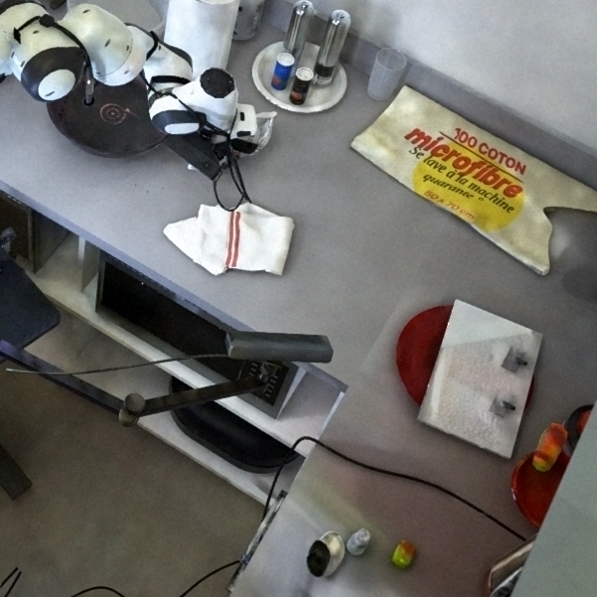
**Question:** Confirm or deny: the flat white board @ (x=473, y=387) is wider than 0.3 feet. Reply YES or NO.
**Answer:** YES

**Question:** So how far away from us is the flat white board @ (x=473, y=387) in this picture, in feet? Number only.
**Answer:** 7.2

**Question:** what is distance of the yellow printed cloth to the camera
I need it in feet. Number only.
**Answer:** 8.2

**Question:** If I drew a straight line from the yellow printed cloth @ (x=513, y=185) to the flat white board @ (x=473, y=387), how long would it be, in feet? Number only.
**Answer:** 1.8

